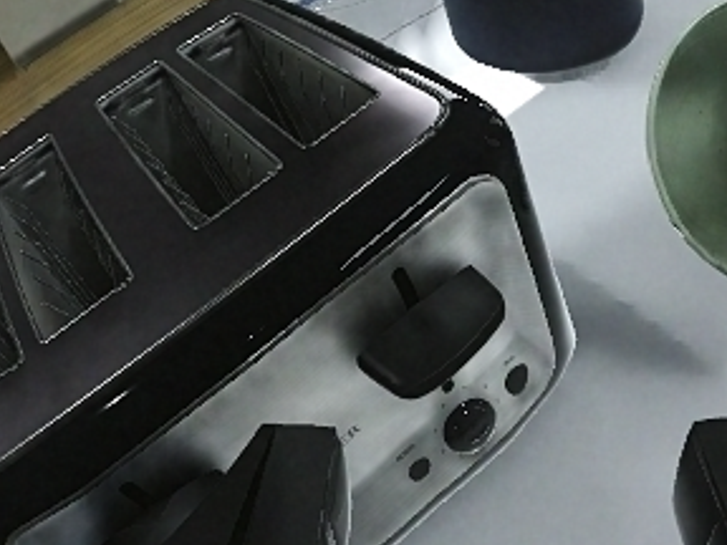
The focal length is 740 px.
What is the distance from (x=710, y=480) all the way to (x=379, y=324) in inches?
6.18

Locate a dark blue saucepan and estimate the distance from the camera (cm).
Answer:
(480,29), 50.1 cm

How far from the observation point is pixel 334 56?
0.290 m

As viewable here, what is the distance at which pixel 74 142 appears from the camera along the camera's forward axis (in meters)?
0.315

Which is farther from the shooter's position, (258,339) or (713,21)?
(713,21)

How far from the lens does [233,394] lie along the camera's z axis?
0.226m

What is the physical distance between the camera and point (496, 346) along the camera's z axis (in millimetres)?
301

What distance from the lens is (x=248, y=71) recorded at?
372mm

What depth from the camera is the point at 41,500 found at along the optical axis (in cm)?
19.9

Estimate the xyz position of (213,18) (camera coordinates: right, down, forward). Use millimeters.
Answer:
(-78, -127, 353)

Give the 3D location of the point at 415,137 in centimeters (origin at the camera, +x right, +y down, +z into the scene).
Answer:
(1.7, -4.5, 24.1)

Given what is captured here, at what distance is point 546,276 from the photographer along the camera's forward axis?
290 millimetres

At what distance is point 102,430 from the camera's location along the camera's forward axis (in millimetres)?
205

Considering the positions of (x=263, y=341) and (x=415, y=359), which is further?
(x=415, y=359)

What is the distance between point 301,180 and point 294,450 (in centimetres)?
14.5

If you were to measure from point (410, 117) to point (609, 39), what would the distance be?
0.303 metres

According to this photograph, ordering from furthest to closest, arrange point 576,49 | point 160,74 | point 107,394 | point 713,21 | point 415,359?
point 576,49 → point 160,74 → point 713,21 → point 415,359 → point 107,394

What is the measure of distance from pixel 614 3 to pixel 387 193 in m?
0.332
